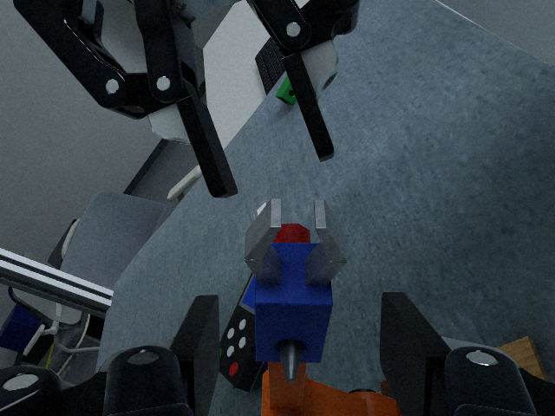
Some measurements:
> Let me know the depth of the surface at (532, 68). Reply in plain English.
Seen from the camera, the surface at (532, 68) lies at a depth of 32.6 centimeters.
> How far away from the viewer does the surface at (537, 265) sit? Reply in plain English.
Relative to the camera, the surface at (537, 265) sits at a depth of 25.9 centimeters.
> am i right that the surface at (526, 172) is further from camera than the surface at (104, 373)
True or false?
true
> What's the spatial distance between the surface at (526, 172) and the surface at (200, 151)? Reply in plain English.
The distance from the surface at (526, 172) to the surface at (200, 151) is 22.4 centimeters.
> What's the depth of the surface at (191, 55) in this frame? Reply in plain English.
From where the picture was taken, the surface at (191, 55) is about 18.4 centimeters away.
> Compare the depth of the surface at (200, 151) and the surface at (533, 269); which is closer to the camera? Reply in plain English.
Of the surface at (200, 151) and the surface at (533, 269), the one in front from the camera's view is the surface at (200, 151).
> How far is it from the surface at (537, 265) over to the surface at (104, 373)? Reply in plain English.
The straight-line distance between the surface at (537, 265) and the surface at (104, 373) is 24.8 centimeters.
